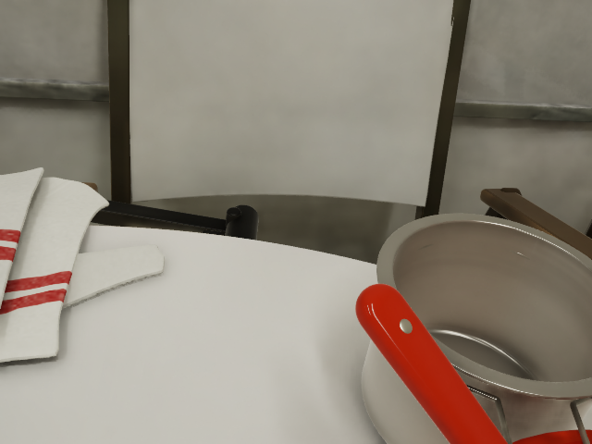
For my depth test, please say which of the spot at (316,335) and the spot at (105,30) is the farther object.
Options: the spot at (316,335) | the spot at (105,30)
the spot at (105,30)
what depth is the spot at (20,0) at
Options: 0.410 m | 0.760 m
0.760 m
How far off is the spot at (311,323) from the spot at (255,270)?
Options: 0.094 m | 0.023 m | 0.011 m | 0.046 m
0.046 m
